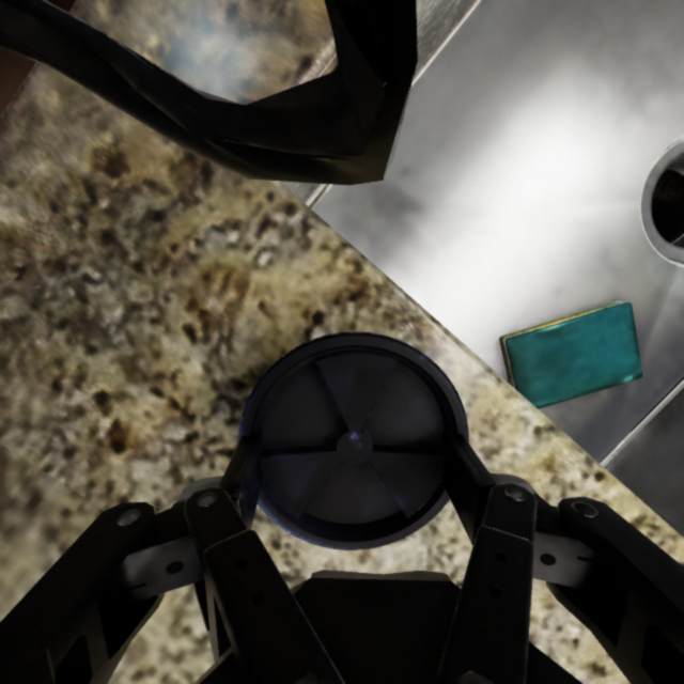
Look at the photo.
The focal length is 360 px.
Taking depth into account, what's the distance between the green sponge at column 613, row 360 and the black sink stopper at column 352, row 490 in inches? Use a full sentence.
The actual distance between the green sponge at column 613, row 360 and the black sink stopper at column 352, row 490 is close to 12.1 inches.

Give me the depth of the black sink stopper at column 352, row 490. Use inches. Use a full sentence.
The range from the camera to the black sink stopper at column 352, row 490 is 5.9 inches.

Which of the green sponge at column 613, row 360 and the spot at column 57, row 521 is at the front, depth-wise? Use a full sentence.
Measured from the camera, the closer of the green sponge at column 613, row 360 and the spot at column 57, row 521 is the spot at column 57, row 521.

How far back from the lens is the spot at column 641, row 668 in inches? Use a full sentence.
The estimated depth of the spot at column 641, row 668 from the camera is 3.0 inches.

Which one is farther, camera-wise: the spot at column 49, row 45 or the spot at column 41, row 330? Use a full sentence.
When the spot at column 49, row 45 and the spot at column 41, row 330 are compared by camera distance, the farther is the spot at column 41, row 330.

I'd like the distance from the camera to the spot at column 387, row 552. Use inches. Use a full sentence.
From where the picture was taken, the spot at column 387, row 552 is about 7.7 inches away.

